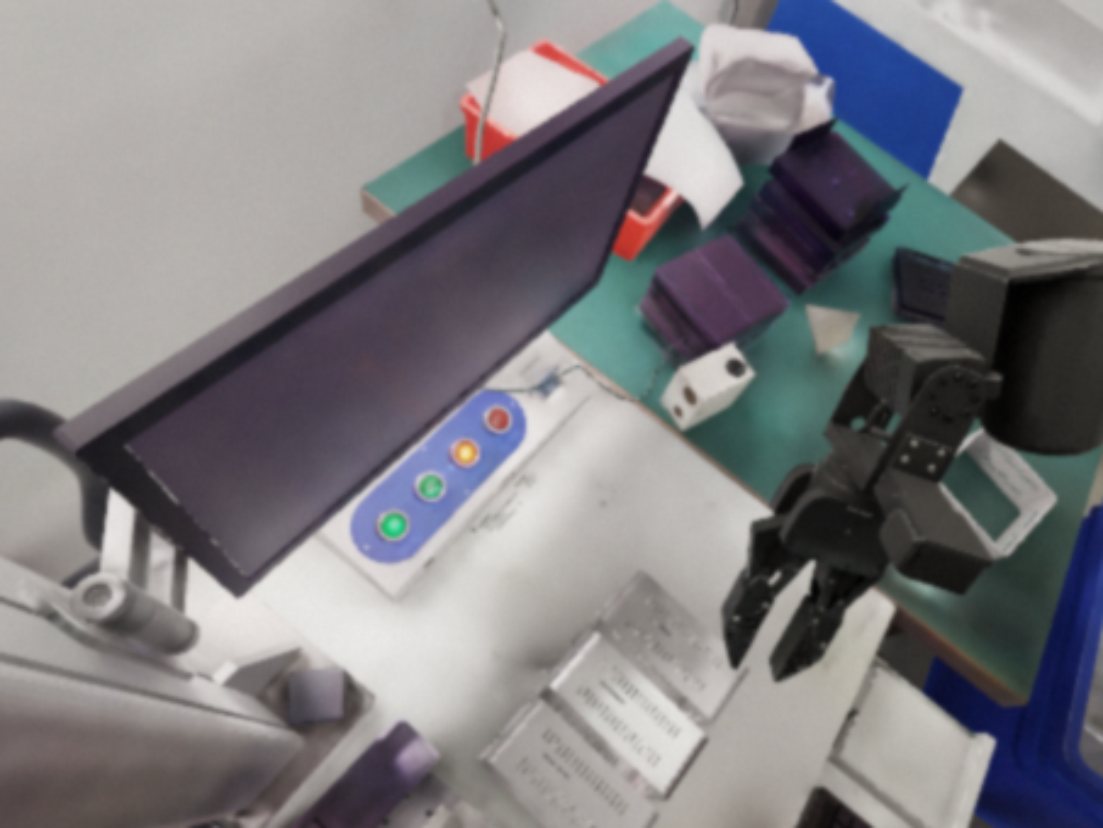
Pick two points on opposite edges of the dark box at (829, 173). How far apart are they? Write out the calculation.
Actual span ≈ 15.7 cm
Edge pixels: (791, 139), (878, 218)
Apparent span = sqrt((878 - 791)^2 + (218 - 139)^2) = 118 px
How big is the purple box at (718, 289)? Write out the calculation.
Actual span ≈ 12.7 cm
Edge pixels: (689, 253), (753, 330)
Apparent span = sqrt((753 - 689)^2 + (330 - 253)^2) = 100 px
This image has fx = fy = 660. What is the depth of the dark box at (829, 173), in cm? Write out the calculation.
Distance from the camera = focal length * actual span / apparent span = 660 * 15.7 / 118 = 87.8 cm
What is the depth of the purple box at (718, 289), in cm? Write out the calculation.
Distance from the camera = focal length * actual span / apparent span = 660 * 12.7 / 100 = 83.8 cm
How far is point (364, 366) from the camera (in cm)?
38.7
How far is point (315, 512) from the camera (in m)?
0.485
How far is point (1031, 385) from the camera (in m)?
0.405
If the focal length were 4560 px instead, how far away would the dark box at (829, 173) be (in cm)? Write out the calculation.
Distance from the camera = focal length * actual span / apparent span = 4560 * 15.7 / 118 = 606.7 cm
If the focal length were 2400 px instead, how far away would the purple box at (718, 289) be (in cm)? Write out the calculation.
Distance from the camera = focal length * actual span / apparent span = 2400 * 12.7 / 100 = 304.8 cm
